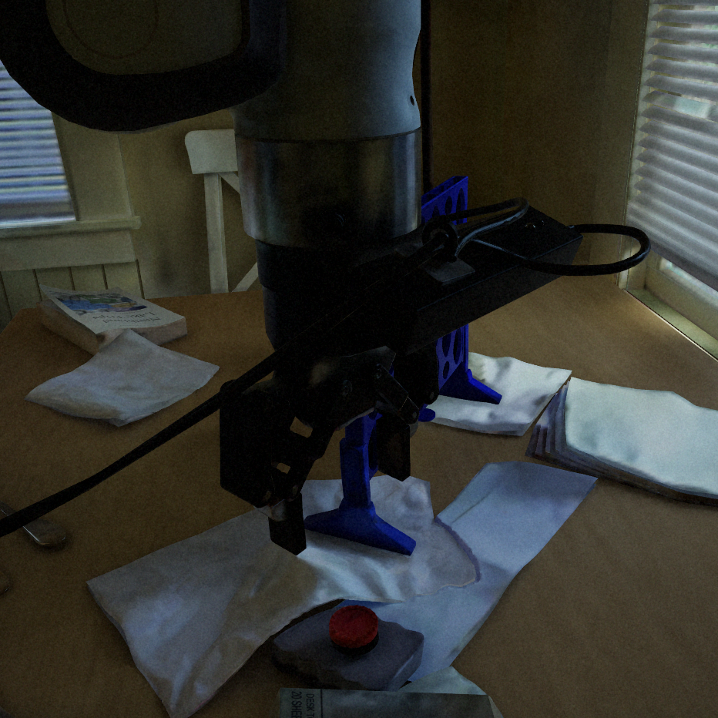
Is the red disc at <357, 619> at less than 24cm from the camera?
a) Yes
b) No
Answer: b)
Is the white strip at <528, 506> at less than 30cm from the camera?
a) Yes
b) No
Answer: b)
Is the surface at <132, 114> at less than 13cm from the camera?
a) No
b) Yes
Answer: a)
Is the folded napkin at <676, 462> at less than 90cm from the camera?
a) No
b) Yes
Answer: b)
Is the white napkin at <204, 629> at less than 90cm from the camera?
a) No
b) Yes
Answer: b)
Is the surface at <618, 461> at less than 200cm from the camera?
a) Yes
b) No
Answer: a)
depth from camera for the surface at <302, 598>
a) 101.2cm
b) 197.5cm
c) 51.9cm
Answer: c)
